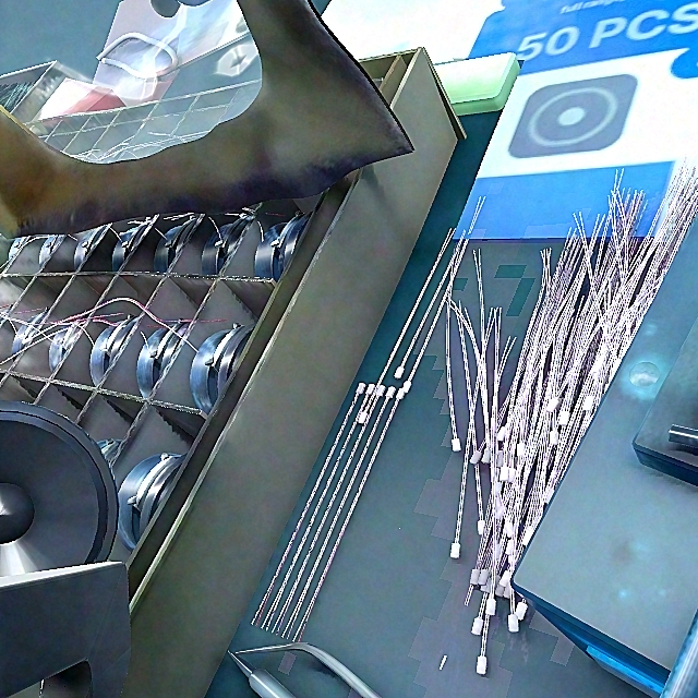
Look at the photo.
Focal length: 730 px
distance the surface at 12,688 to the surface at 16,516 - 13.8 cm
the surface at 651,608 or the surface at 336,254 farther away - the surface at 336,254
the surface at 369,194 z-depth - 36.3 cm
